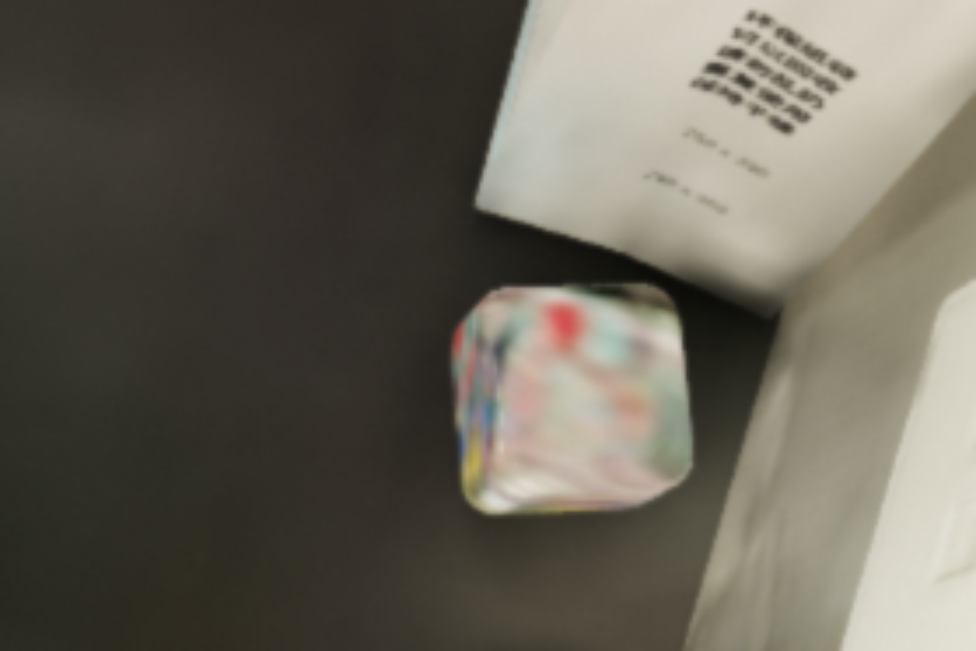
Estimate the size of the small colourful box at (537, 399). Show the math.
True span ≈ 5.3 cm
Edges: (455, 403), (684, 393)
Apparent span = sqrt((684 - 455)^2 + (403 - 393)^2) = 229 px
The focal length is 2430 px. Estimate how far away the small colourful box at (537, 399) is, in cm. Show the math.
Distance from the camera = focal length * true span / apparent span = 2430 * 5.3 / 229 = 56.2 cm
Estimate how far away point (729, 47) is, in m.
0.478
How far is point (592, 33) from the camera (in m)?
0.482
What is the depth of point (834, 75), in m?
0.468
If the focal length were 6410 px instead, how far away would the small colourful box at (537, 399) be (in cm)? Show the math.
Distance from the camera = focal length * true span / apparent span = 6410 * 5.3 / 229 = 148.4 cm
